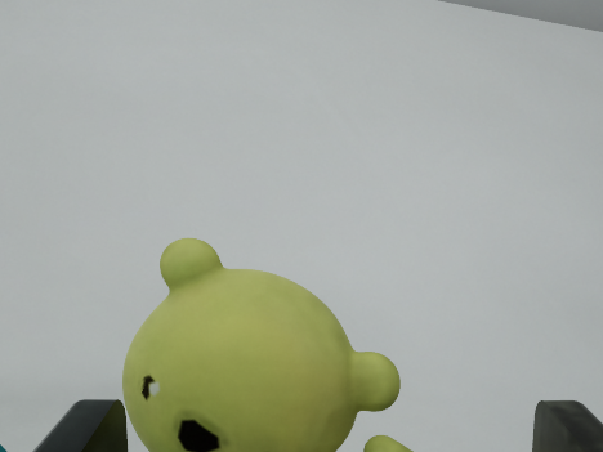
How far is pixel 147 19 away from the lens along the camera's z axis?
0.51 metres

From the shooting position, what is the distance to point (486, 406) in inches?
11.46

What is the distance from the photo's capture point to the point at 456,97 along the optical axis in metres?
0.55

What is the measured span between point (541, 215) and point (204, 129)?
0.22m

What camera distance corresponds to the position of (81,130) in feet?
1.24

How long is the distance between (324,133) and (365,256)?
121 mm

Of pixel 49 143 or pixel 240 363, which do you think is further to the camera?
pixel 49 143

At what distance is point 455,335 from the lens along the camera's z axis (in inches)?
12.70

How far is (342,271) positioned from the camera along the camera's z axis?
1.113 feet

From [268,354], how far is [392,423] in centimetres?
16.7

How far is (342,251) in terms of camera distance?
35.2cm

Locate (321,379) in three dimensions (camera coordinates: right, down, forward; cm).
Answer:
(0.4, 2.8, 12.3)

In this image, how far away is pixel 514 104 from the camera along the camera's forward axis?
0.57 meters

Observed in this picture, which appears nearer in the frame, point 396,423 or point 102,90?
point 396,423

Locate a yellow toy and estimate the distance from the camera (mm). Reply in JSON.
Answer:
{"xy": [231, 433], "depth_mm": 118}

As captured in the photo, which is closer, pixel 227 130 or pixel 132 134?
pixel 132 134

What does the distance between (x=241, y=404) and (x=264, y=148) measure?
30.5cm

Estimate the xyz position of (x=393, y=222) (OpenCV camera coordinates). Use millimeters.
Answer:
(52, -2, 386)
